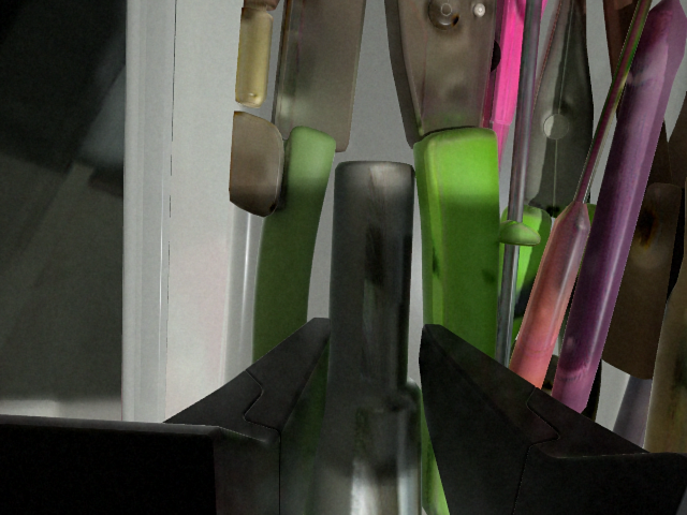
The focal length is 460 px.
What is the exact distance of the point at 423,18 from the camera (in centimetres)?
10.8

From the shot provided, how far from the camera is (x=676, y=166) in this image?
0.430ft

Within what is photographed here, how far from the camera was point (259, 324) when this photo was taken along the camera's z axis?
11.6 centimetres

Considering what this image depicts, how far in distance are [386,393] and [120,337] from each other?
0.250 feet

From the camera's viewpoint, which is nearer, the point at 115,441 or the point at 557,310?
the point at 115,441

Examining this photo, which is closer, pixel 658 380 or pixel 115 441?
pixel 115 441

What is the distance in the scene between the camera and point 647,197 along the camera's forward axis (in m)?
0.127

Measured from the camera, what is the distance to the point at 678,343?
11.6 cm

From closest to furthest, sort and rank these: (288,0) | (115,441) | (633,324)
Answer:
(115,441)
(288,0)
(633,324)

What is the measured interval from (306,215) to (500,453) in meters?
0.070

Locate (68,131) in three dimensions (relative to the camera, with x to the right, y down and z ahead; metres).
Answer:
(-0.072, -0.033, 0.121)

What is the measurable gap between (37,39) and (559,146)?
0.139 metres

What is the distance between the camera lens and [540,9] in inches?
4.46

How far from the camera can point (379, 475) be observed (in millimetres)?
111

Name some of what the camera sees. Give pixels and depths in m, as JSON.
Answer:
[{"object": "translucent red screwdriver", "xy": [555, 254], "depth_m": 0.121}]

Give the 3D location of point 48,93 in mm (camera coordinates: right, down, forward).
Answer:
(-75, -42, 119)

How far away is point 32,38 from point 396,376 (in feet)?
0.408

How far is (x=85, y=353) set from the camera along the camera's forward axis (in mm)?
130
